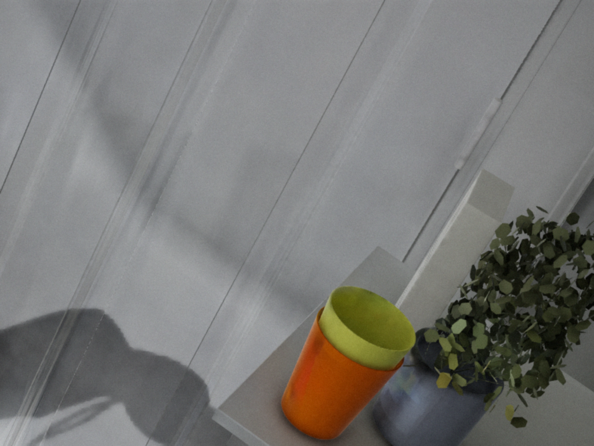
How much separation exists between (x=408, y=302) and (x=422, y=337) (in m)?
0.076

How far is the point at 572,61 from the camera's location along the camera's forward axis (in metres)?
1.424

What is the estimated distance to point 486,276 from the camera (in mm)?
1092

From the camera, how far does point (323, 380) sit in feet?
3.482

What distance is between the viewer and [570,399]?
1346mm

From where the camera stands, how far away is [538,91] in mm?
1447

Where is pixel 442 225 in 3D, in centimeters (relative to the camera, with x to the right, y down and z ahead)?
(16.4, 0.2, 153.5)

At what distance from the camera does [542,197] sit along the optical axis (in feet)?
4.866

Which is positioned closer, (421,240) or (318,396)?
(318,396)

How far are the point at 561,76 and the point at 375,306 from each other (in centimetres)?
45.0

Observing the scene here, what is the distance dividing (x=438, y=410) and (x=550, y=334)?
12.0cm

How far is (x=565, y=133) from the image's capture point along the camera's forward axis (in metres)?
1.451

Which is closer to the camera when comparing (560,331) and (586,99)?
(560,331)

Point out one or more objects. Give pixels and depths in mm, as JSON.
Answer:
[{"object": "pale grey rectangular block", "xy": [485, 190], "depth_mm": 1214}, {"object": "yellow-green cup", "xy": [361, 324], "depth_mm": 1110}, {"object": "potted plant", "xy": [466, 378], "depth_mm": 1142}, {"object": "orange cup", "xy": [326, 391], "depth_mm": 1064}]

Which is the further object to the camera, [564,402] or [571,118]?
[571,118]

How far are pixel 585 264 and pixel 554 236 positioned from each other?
35 mm

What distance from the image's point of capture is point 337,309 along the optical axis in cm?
109.8

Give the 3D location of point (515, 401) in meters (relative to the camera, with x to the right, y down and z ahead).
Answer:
(0.207, 0.168, 1.293)
